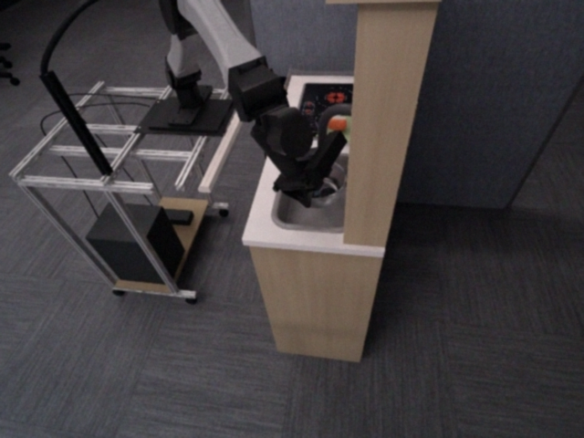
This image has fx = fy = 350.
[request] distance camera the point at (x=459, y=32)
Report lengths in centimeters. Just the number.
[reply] 103
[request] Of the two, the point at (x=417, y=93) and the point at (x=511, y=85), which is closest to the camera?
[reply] point at (x=417, y=93)
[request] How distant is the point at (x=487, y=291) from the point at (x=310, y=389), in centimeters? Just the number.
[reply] 73
